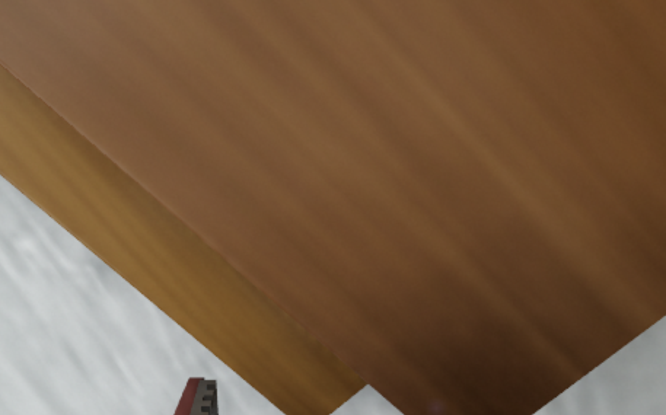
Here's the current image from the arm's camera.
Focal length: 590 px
Q1. Which one is less deep in the scene, the spot at 98,364 or the spot at 88,0? Answer in a sentence.
A1. Of the spot at 98,364 and the spot at 88,0, nearest the camera position is the spot at 88,0.

Q2. Need depth of the spot at 124,25 from the camera. (Unit: inches) Answer in a sentence.
A2. The camera is separated from the spot at 124,25 by 3.4 inches.

Q3. Checking: how far is the spot at 47,259 from my camera right now in inches? Answer in a sentence.
A3. From the viewpoint of this photo, the spot at 47,259 is 6.0 inches away.

Q4. Need to know the nearer one: the spot at 567,22 or the spot at 187,414. Answer in a sentence.
A4. Between the spot at 187,414 and the spot at 567,22, the nearer to the camera turns out to be the spot at 567,22.

Q5. How far off is the spot at 12,86 from whoever took this picture in inches? Answer in a sentence.
A5. From the viewpoint of this photo, the spot at 12,86 is 4.4 inches away.

Q6. Any idea how far the spot at 47,259 is from the spot at 124,25 in inches? Answer in a sentence.
A6. distance from the spot at 47,259 to the spot at 124,25 is roughly 3.5 inches

Q7. Tell me how far it is between the spot at 567,22 and the spot at 187,414. (Unit: inches) Answer in a sentence.
A7. A string stretched from the spot at 567,22 to the spot at 187,414 would measure 4.2 inches.

